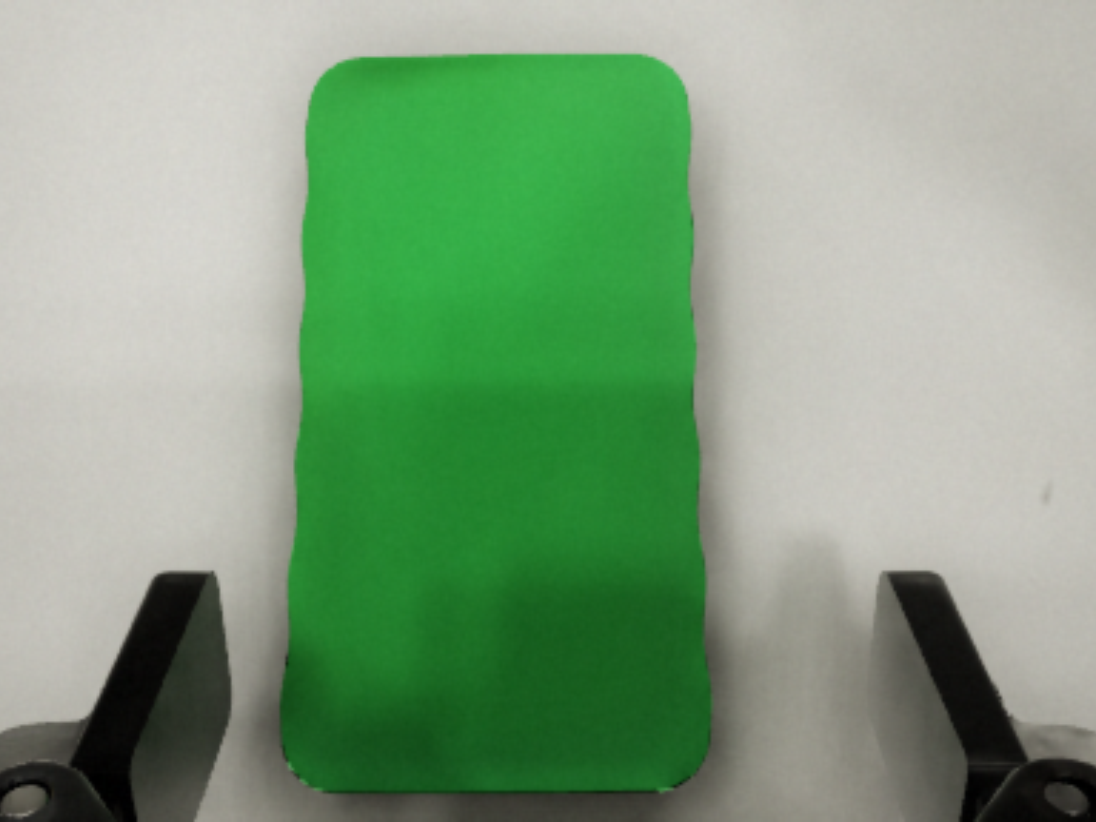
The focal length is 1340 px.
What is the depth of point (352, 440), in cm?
18.2
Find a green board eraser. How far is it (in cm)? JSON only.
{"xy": [475, 355], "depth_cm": 18.5}
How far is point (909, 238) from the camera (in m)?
0.210
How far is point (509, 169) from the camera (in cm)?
19.2
